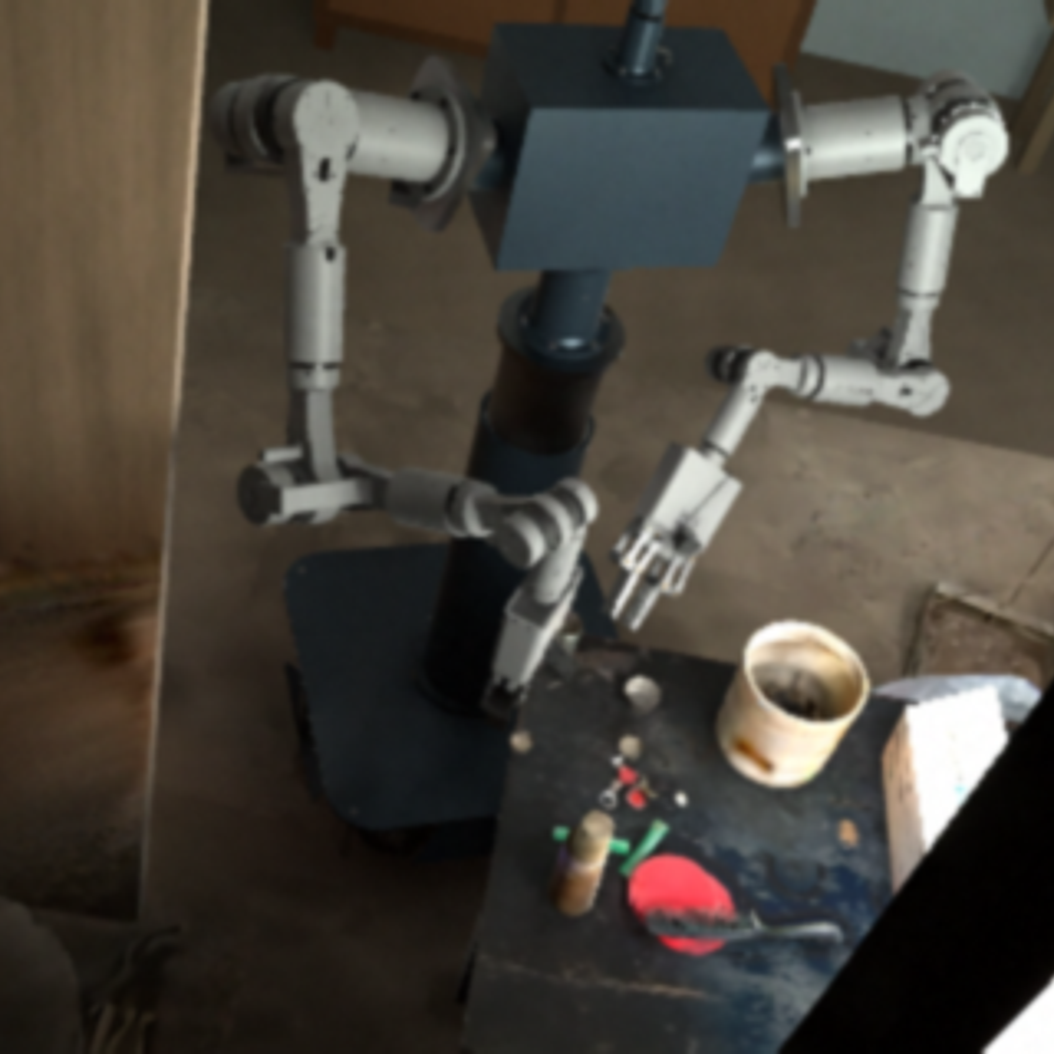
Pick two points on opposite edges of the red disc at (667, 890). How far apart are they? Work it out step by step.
Real size ≈ 9.5 cm
Edges: (629, 890), (717, 890)
Size in pixels = 717 - 629 = 88 px
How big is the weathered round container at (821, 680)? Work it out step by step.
Real size ≈ 19.0 cm
Edges: (751, 780), (826, 630)
Size in pixels = √((826 - 751)² + (780 - 630)²) = 168 px
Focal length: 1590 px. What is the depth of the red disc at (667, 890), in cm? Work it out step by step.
Distance from the camera = focal length × real size / size in pixels = 1590 × 9.5 / 88 = 171.6 cm
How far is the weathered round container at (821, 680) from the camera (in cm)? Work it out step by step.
Distance from the camera = focal length × real size / size in pixels = 1590 × 19.0 / 168 = 179.8 cm
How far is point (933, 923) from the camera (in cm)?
100.6
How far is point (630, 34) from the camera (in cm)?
166.6
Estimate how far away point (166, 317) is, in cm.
147.6
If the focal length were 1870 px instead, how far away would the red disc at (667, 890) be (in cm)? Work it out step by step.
Distance from the camera = focal length × real size / size in pixels = 1870 × 9.5 / 88 = 201.9 cm
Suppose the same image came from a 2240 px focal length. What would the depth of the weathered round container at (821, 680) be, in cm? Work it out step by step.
Distance from the camera = focal length × real size / size in pixels = 2240 × 19.0 / 168 = 253.3 cm
